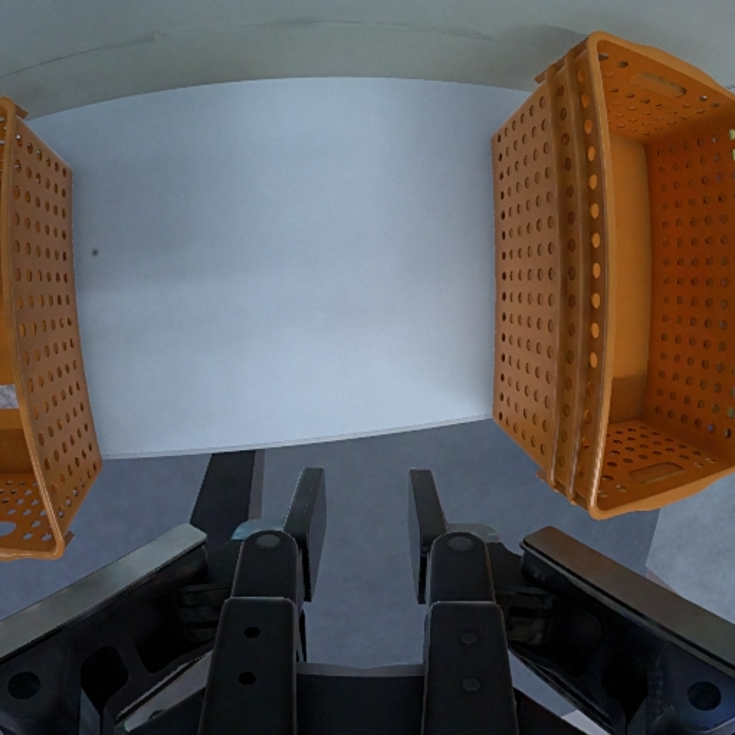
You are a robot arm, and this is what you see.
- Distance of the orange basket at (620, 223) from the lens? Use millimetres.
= 314
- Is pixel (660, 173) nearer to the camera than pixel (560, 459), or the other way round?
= pixel (560, 459)
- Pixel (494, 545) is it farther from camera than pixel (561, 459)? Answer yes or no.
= no
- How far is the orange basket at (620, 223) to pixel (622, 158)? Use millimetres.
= 59
